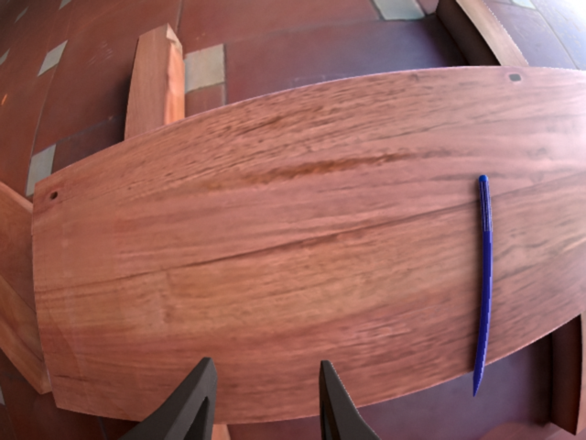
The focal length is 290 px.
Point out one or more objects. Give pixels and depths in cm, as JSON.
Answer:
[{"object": "blue pen", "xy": [485, 210], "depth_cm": 15.5}]

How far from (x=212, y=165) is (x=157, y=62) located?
0.213 metres

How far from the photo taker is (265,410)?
0.493 ft

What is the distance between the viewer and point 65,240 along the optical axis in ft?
0.617

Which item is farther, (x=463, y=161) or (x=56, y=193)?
(x=56, y=193)

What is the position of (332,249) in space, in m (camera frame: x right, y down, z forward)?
(0.023, 0.017, 0.166)

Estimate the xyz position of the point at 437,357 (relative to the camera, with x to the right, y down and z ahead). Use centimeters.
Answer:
(8.7, 8.3, 14.6)

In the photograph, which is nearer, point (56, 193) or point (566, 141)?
point (566, 141)

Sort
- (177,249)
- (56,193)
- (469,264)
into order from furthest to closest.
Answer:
1. (56,193)
2. (177,249)
3. (469,264)

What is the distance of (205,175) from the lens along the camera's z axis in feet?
0.604

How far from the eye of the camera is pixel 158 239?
0.586 feet

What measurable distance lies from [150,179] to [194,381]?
0.152 metres

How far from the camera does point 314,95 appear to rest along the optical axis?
18.8 centimetres

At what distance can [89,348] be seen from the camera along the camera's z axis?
0.552ft

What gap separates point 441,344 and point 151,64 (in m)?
0.394

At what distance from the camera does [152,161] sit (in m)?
0.191

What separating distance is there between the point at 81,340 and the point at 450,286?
0.865 feet

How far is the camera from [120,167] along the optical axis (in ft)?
0.637
